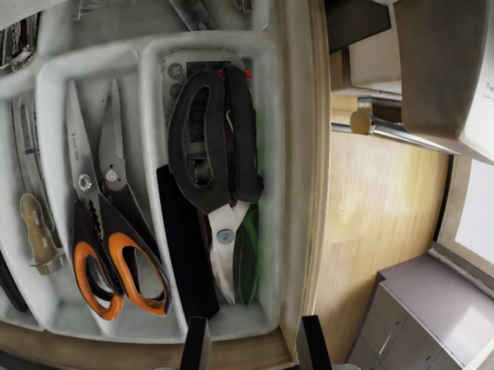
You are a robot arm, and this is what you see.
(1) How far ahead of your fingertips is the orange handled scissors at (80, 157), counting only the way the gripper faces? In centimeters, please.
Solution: Estimated 8.8 cm.
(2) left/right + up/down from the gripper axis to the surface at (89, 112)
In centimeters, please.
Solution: To line the gripper up with the surface at (89, 112) in its own frame, it should move 14.6 cm to the left and 10.0 cm up.
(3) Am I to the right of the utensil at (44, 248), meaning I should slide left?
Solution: yes
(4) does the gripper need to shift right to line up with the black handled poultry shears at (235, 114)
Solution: no
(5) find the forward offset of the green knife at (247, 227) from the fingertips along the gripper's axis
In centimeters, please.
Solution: Approx. 12.7 cm.
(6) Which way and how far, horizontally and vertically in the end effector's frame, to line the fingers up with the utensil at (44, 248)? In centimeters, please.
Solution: Aligning the claw with the utensil at (44, 248) in gripper coordinates takes 20.5 cm to the left and 2.1 cm down.
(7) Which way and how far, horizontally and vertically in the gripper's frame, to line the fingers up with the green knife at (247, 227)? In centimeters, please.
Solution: The in-plane displacement from the gripper axis to the green knife at (247, 227) amounts to 0.3 cm to the left and 1.5 cm down.
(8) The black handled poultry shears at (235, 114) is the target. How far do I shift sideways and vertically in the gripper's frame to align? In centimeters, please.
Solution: Move 1.2 cm to the left and 8.8 cm up.
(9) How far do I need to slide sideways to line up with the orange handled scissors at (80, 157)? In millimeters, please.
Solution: My estimate is 138 mm to the left.
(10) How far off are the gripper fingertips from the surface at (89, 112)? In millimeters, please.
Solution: 212 mm from the fingertips.
